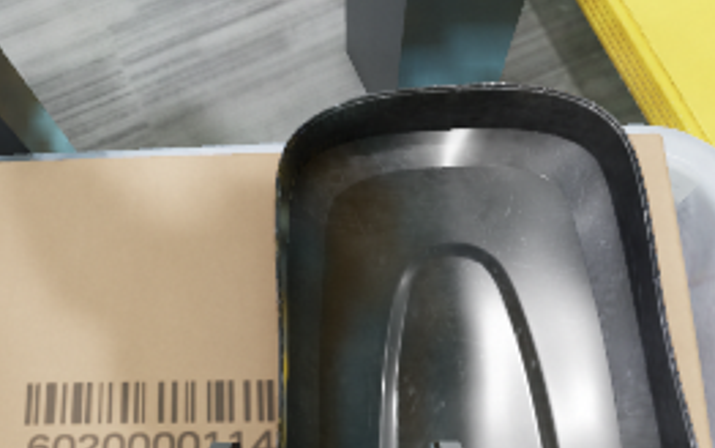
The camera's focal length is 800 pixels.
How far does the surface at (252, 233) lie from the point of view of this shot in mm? Close to 342 mm.
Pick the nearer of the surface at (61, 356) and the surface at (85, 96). The surface at (61, 356), I think.
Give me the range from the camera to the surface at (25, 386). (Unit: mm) Around 320 mm.
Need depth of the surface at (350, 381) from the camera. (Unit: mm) Its depth is about 313 mm.
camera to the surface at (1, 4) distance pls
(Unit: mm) Approximately 1083 mm.
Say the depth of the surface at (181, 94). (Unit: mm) It's roughly 1037 mm from the lens.
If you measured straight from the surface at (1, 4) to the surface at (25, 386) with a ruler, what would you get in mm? 903 mm
